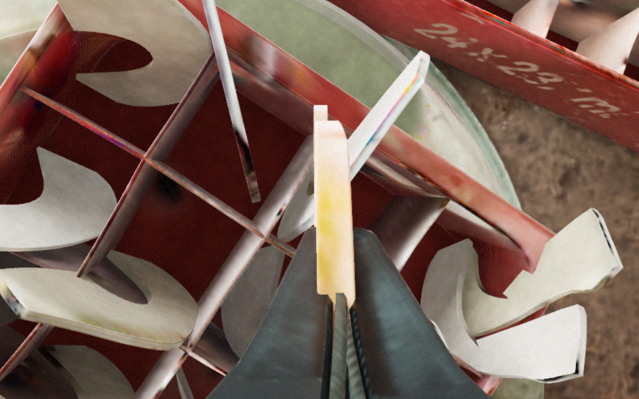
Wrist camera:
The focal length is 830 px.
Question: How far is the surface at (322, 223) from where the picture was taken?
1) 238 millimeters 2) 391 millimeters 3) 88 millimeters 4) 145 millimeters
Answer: 3

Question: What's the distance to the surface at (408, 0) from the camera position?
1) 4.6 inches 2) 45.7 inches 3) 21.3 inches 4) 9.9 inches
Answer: 3

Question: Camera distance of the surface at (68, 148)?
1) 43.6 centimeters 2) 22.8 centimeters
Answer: 1

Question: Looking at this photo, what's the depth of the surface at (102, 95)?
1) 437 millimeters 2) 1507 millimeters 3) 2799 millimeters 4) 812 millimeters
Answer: 1

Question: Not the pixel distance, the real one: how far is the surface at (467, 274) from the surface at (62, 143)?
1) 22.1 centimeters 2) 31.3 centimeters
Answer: 1

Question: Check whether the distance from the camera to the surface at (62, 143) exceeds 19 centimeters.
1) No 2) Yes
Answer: 2

